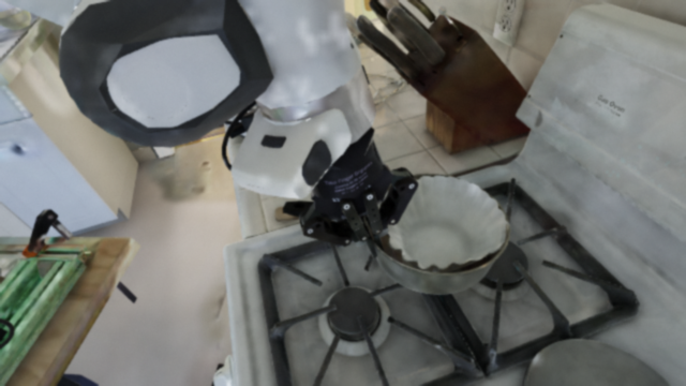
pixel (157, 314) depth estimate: 153.8 cm
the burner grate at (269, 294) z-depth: 50.3 cm
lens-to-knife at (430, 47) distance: 52.7 cm
